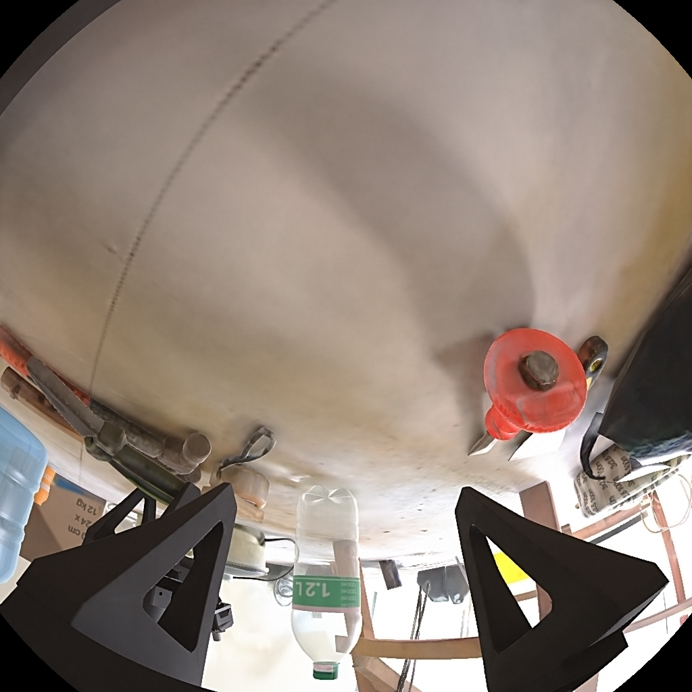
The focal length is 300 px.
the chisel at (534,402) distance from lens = 15.9 centimeters.
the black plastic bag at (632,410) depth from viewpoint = 19.5 centimeters.
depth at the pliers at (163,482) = 17.5 centimeters.
